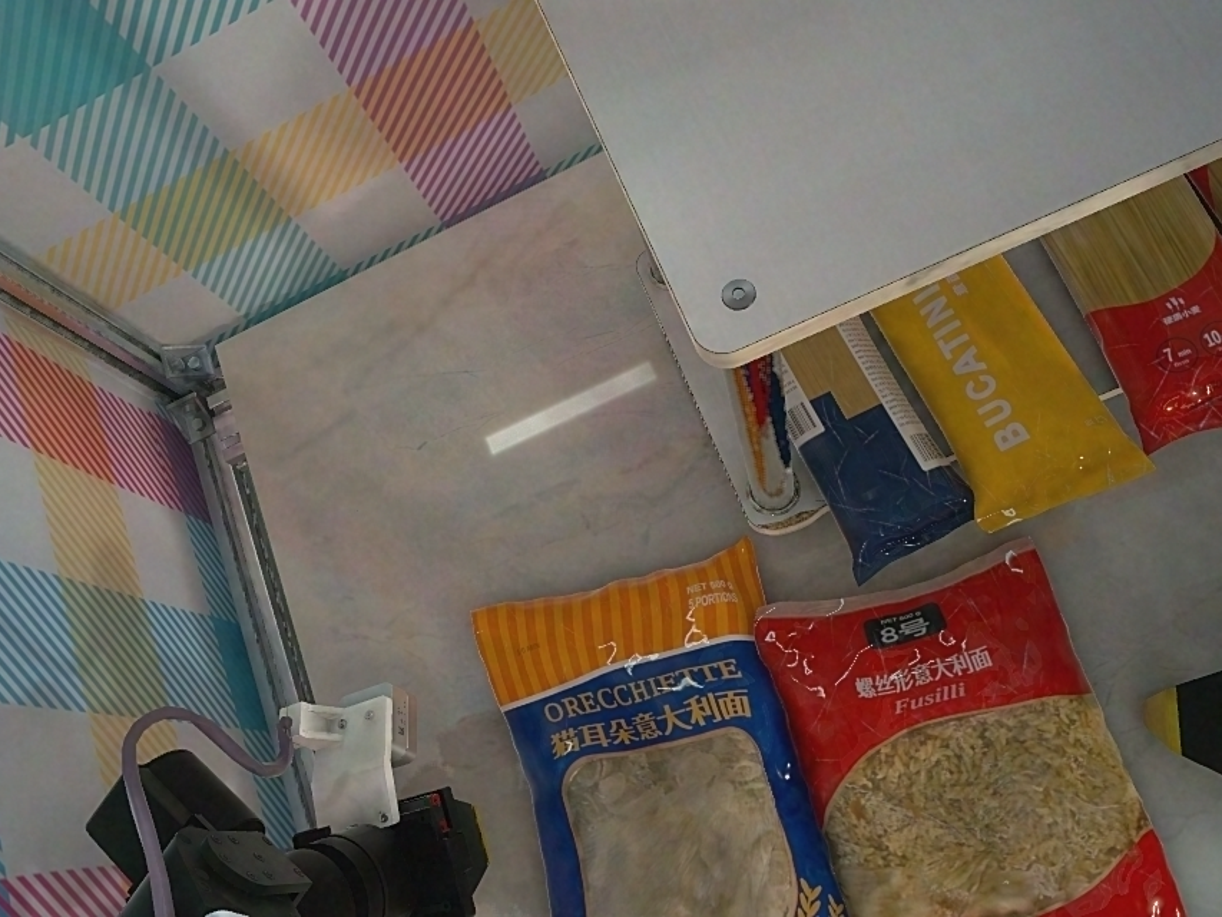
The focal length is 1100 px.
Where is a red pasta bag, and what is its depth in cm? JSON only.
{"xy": [966, 745], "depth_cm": 60.0}
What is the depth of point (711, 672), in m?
0.635
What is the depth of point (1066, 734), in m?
0.591
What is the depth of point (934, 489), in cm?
59.0
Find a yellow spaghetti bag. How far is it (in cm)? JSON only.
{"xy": [1056, 450], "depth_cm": 57.5}
